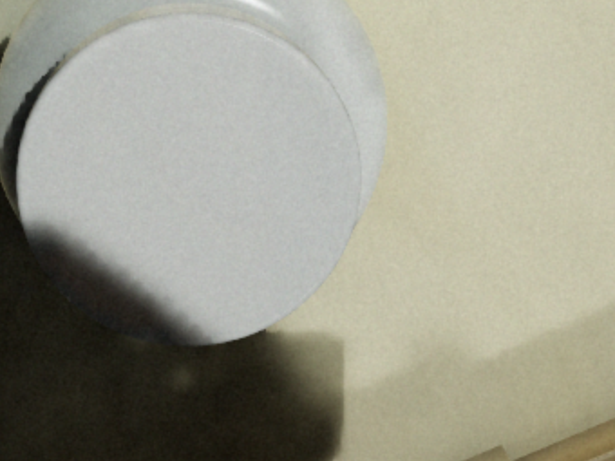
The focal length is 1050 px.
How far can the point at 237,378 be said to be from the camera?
242 millimetres

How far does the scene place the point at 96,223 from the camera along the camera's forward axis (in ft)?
0.396

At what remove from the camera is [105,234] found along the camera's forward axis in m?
0.121

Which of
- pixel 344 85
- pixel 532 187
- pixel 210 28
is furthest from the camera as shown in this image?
pixel 532 187

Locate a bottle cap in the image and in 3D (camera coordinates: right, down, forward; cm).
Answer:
(203, 203), at (-1.2, -0.3, 12.2)

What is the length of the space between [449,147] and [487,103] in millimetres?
12

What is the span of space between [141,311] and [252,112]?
0.090ft

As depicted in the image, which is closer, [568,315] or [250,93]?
[250,93]

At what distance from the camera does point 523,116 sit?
0.754 ft

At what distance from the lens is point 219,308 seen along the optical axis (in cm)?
12.6

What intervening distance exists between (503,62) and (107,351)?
10.7 cm

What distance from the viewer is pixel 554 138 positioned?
0.762ft

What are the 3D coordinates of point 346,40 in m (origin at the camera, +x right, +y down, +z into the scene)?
(0.005, -0.026, 0.142)

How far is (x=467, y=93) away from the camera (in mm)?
226

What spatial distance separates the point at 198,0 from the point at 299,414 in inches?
5.27

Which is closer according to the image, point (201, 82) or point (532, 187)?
point (201, 82)

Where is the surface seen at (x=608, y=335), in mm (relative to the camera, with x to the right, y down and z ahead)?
(67, 24, 250)

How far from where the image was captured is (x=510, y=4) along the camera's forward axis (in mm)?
221
